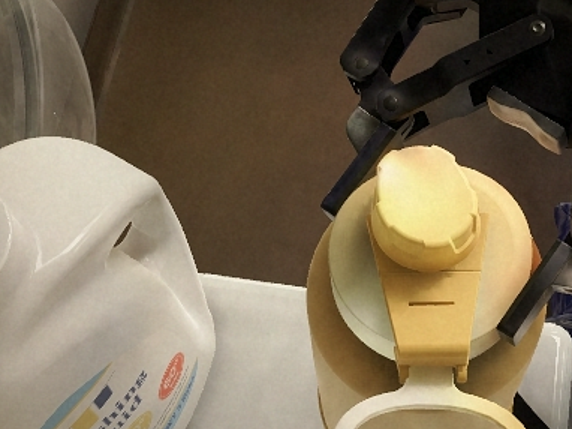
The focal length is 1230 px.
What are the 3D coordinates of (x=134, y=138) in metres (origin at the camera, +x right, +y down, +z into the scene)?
(-0.266, -0.134, 2.196)

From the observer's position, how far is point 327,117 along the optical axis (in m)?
2.173

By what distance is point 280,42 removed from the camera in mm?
2252

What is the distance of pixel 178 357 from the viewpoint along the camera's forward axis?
0.703 m

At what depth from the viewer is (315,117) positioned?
7.138ft

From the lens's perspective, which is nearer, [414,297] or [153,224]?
[414,297]

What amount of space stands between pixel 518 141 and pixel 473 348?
174.0 centimetres

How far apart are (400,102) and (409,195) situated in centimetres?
4.7

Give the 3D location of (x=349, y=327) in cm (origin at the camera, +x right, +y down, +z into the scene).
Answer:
(2.3, 4.0, 43.9)

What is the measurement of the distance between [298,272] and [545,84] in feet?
5.365

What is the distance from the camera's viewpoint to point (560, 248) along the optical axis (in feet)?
1.333

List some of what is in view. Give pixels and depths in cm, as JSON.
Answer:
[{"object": "white laundry detergent jug", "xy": [129, 342], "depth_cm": 62.7}]

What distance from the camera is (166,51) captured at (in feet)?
7.444

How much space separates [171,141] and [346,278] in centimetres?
179.1

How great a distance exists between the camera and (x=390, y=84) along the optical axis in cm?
43.9

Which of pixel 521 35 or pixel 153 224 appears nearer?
pixel 521 35

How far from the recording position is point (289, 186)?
2121 mm

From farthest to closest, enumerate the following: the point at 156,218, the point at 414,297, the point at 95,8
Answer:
the point at 95,8, the point at 156,218, the point at 414,297
